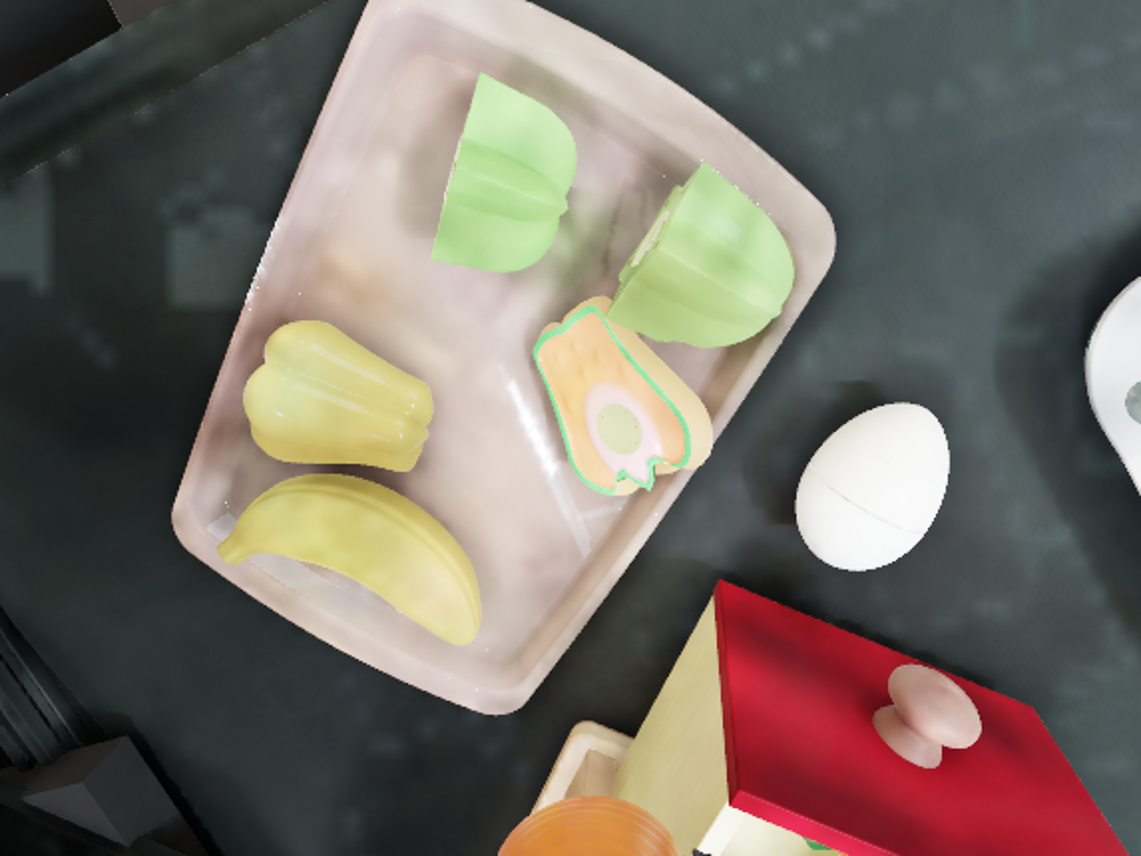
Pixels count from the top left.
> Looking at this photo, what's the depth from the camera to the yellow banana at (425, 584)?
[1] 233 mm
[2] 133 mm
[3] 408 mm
[1]
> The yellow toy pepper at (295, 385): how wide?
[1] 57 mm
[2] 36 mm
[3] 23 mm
[1]
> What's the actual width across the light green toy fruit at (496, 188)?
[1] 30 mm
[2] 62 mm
[1]
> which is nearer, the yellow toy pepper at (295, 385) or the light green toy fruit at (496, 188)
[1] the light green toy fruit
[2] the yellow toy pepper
[1]
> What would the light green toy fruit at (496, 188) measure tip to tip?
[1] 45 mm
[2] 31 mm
[1]
